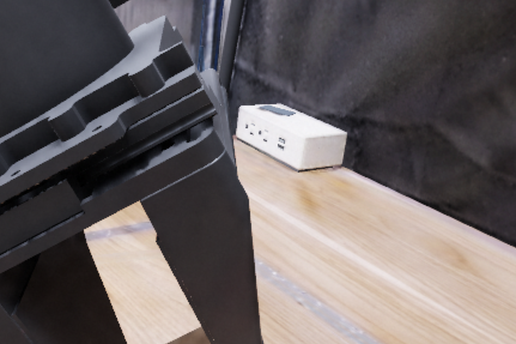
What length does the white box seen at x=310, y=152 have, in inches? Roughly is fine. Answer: I'd say 6 in.
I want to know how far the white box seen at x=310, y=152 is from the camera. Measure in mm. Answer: That's 908 mm.
